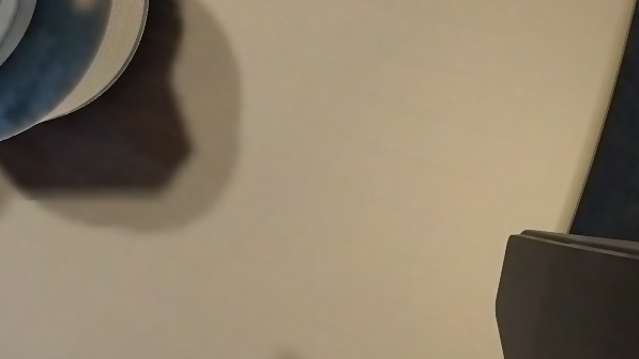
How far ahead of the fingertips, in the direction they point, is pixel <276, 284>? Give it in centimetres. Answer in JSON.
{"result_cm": 9.1}
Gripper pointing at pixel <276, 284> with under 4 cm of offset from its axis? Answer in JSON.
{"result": false}
